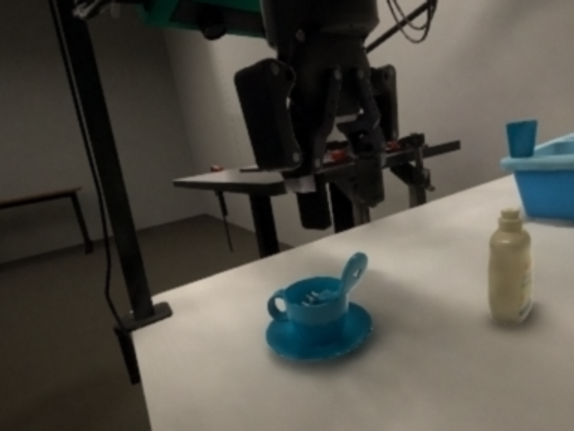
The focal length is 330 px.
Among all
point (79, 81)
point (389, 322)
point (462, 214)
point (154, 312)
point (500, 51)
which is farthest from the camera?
point (500, 51)

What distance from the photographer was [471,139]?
47.54 inches

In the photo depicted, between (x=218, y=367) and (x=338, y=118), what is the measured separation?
0.745 ft

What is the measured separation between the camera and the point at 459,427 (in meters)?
0.19

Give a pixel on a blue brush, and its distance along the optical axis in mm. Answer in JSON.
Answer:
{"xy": [352, 264], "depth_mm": 240}

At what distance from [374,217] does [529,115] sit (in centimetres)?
88.6

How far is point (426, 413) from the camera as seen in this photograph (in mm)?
204

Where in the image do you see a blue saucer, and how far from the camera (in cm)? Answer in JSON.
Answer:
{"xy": [275, 332], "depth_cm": 31.5}

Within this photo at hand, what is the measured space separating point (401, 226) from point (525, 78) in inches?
32.07

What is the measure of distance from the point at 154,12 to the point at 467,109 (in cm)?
125.5

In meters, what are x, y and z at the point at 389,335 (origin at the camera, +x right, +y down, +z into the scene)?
(0.091, 0.106, 0.288)

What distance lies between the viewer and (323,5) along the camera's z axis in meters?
0.18

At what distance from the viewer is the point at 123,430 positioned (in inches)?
44.30

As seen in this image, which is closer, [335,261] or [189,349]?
[189,349]

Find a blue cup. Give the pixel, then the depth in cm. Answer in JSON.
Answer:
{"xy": [316, 332], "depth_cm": 27.5}

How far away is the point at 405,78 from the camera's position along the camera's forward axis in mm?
1393

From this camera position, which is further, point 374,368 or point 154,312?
point 154,312

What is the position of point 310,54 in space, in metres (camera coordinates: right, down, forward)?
(0.014, -0.096, 0.197)

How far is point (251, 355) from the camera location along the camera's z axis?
0.974ft

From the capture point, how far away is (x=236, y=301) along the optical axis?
410 millimetres
